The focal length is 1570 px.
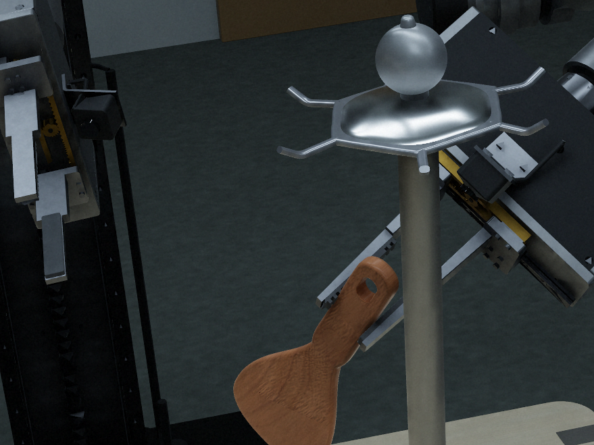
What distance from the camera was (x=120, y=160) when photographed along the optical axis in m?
1.628

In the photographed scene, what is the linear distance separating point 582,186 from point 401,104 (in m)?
0.207

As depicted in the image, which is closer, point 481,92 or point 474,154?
point 481,92

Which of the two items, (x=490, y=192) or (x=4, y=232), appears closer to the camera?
(x=490, y=192)

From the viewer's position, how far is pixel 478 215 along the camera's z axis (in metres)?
0.890

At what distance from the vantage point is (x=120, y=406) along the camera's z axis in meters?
1.712

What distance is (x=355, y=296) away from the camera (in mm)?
846

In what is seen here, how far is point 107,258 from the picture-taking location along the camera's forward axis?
1587mm

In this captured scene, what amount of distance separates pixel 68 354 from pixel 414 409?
90.3 centimetres

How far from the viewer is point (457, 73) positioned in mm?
888

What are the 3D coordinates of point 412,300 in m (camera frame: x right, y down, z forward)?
(0.055, 0.037, 0.749)

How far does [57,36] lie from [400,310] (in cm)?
31.3

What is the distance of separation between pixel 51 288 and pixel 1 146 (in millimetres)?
155

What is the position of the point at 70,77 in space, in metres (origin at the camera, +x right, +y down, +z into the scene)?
(-0.150, -0.096, 1.038)

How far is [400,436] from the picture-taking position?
1.155m

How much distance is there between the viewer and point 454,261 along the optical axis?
2.828 ft

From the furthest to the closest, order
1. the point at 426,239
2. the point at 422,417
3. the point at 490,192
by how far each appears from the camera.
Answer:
the point at 490,192
the point at 422,417
the point at 426,239
